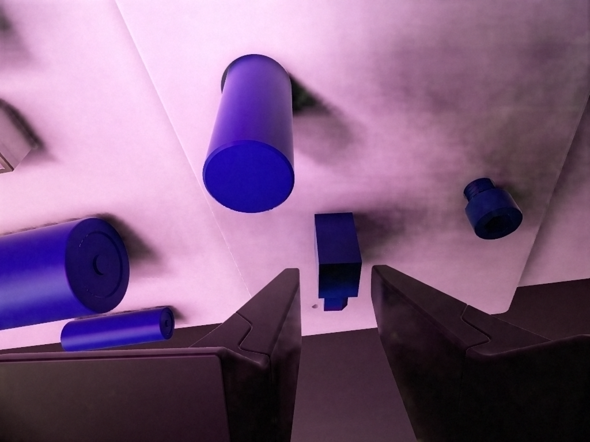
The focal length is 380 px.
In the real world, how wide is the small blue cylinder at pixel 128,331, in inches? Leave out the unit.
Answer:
0.6
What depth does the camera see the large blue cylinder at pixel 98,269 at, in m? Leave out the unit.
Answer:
0.129
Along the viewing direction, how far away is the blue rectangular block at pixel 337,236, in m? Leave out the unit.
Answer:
0.113
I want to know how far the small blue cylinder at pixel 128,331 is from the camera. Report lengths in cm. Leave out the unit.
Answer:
17.1
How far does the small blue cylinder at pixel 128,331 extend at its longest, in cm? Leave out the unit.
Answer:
5.1
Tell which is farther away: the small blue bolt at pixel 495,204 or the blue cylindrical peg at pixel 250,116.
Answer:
small blue bolt
